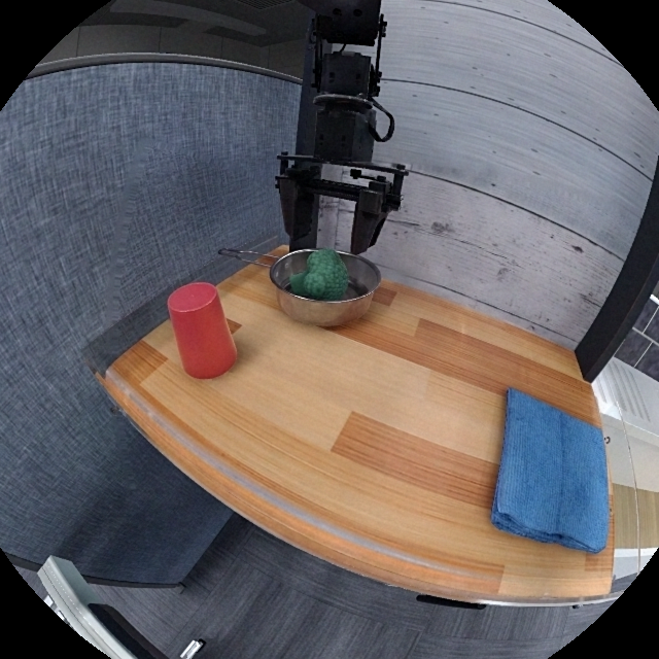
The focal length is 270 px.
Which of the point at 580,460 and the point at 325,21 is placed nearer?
the point at 325,21

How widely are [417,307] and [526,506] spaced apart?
195mm

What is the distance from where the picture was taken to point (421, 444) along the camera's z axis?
14.3 centimetres

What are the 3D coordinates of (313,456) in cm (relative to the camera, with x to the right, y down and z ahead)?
(-0.9, 6.8, 13.5)

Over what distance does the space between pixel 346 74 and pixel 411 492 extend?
245mm

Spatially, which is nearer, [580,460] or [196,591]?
[580,460]

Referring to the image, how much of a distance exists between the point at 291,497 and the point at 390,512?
0.164ft

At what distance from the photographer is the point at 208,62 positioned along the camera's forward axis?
148 millimetres

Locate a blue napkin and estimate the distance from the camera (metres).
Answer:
[547,456], 0.122 metres

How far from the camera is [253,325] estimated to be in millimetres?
214

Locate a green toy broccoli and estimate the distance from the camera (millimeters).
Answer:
(314,283), 205 millimeters

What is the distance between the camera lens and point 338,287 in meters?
0.218

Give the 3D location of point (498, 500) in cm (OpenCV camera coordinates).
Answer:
(9.1, 9.2, 10.5)

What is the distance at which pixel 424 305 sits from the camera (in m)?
0.257

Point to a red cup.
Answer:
(212, 338)

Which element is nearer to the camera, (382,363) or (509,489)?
(509,489)

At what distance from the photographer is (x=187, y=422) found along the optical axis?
0.141 metres

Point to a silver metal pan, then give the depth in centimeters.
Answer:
(326, 312), 20.5 centimeters

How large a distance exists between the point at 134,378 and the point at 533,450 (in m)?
0.277

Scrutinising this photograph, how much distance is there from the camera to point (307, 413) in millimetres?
156

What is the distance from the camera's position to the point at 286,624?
1.138 feet
